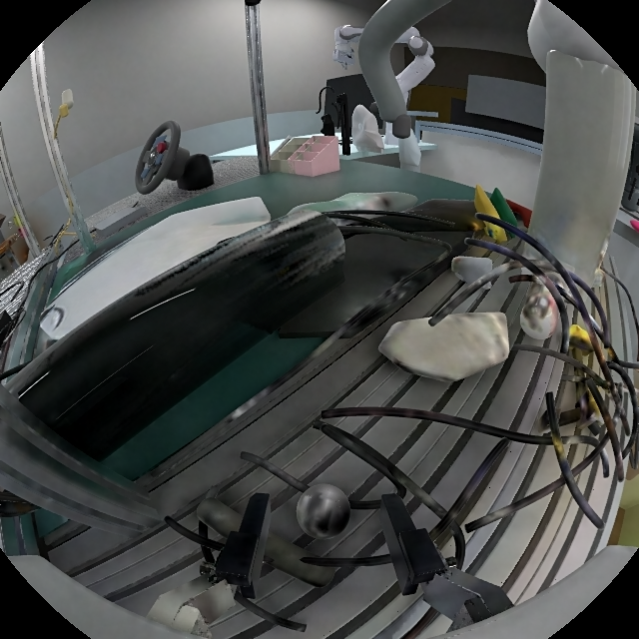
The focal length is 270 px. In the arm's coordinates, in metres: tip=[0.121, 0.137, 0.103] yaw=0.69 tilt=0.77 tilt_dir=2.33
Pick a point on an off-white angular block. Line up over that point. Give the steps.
Off-white angular block: pixel (444, 342)
Going straight down, the gripper lands at: (327, 513)
Offset right in the image ~ 0.093 m
Offset up in the image ~ 0.110 m
Image right, in the arm's axes = (cos(yaw), sin(yaw)) = (cos(0.69), sin(0.69)) = (0.771, 0.637)
Image up, in the arm's axes = (-sin(yaw), cos(yaw)) = (-0.637, 0.771)
Move = offset right * image right + offset up * image up = 0.093 * (0.771, 0.637) + 0.110 * (-0.637, 0.771) = (0.002, 0.144) m
Goal = tip + move = (0.121, 0.137) + (0.002, 0.144) = (0.123, 0.281) m
Distance to move = sqrt(0.002**2 + 0.144**2) = 0.144 m
Already lined up (within 0.02 m)? 0.144 >= 0.02, so no
